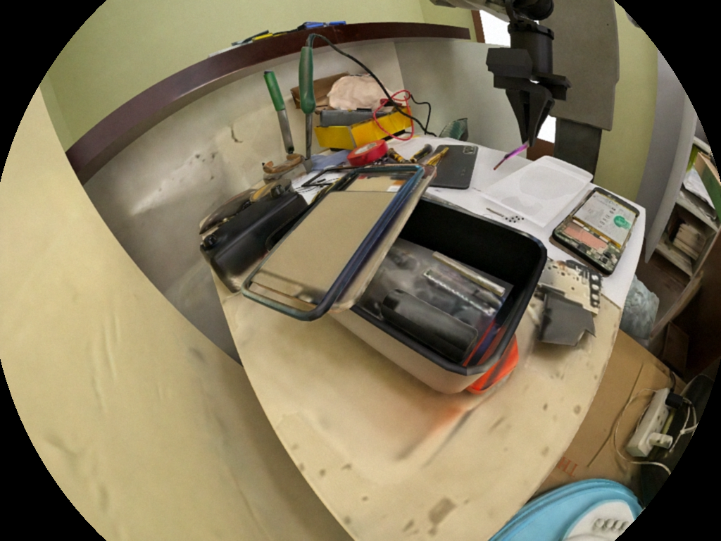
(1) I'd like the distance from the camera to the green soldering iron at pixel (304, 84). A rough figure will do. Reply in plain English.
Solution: The green soldering iron at pixel (304, 84) is at a depth of 34 cm.
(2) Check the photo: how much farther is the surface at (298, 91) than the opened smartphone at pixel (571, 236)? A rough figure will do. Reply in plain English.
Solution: The surface at (298, 91) sits deeper in the scene than the opened smartphone at pixel (571, 236), by 30 cm.
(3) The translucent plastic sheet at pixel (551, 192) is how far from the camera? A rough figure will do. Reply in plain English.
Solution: The camera sees the translucent plastic sheet at pixel (551, 192) at a depth of 23 cm.
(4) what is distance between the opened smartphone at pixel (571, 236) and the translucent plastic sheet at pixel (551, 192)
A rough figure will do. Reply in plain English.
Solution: A straight line from the opened smartphone at pixel (571, 236) to the translucent plastic sheet at pixel (551, 192) would be 8 cm long.
